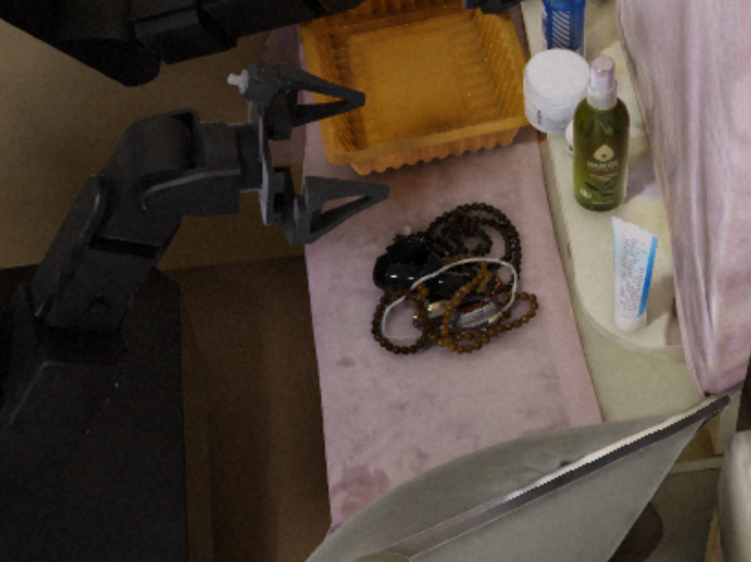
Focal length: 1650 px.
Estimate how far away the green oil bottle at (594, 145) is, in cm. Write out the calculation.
Real size ≈ 4.6 cm
Edge pixels: (573, 145), (627, 145)
Apparent size = 627 - 573 = 54 px
Distance = focal length × real size / apparent size = 1650 × 4.6 / 54 = 140.6 cm
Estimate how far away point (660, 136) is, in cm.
140.5
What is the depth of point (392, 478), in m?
1.422
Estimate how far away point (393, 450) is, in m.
1.439
